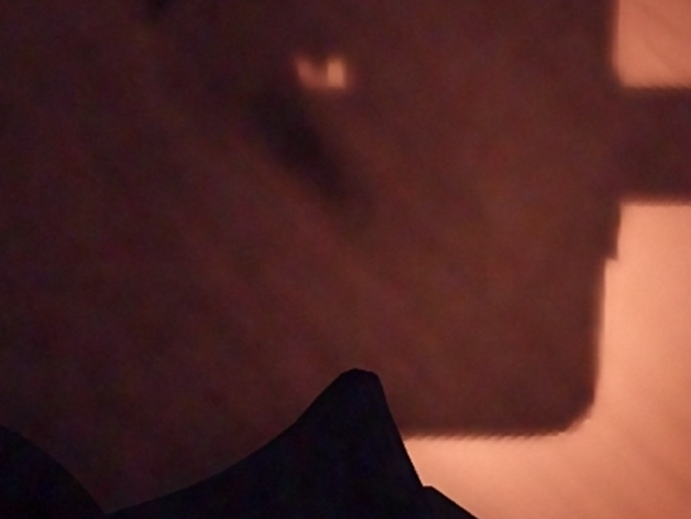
the point at (96, 304) z-depth ... 16.2 centimeters
closest between the point at (317, 438) and the point at (126, 330) ... The point at (317, 438)
the point at (153, 334) camera distance ... 16.3 centimeters
the point at (83, 227) depth ... 15.9 centimeters
